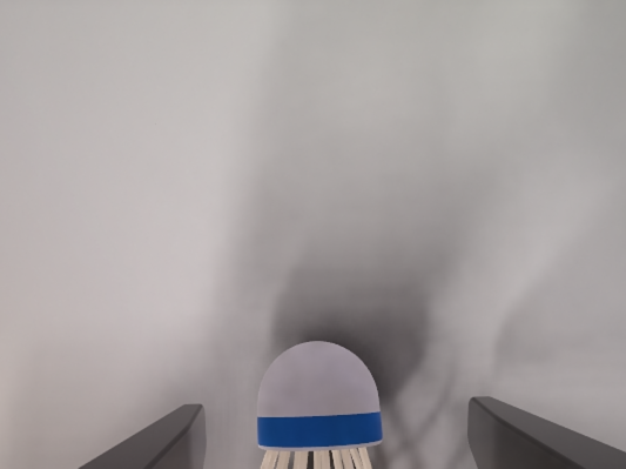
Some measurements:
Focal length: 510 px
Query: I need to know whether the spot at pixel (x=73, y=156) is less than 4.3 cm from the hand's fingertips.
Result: no
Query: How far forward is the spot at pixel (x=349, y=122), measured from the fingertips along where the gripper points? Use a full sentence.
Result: The spot at pixel (x=349, y=122) lies ahead of the gripper tips, along the gripper axis, by 3 cm.
